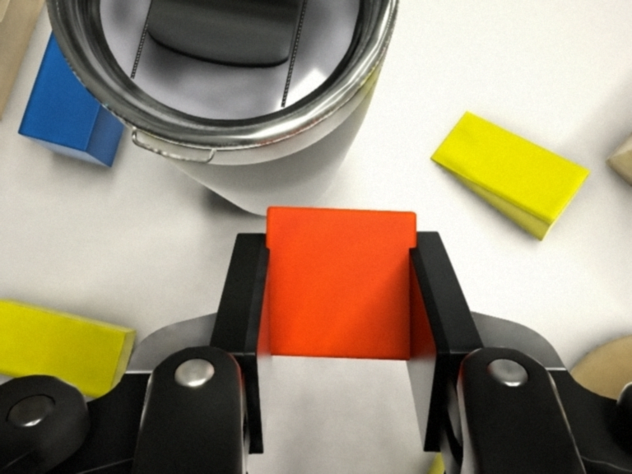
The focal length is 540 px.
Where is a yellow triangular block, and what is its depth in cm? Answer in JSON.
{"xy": [510, 178], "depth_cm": 23.6}
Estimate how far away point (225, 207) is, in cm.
25.0
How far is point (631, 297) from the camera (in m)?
0.247
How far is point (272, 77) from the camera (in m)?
0.114
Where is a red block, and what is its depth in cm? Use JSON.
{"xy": [342, 264], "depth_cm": 10.3}
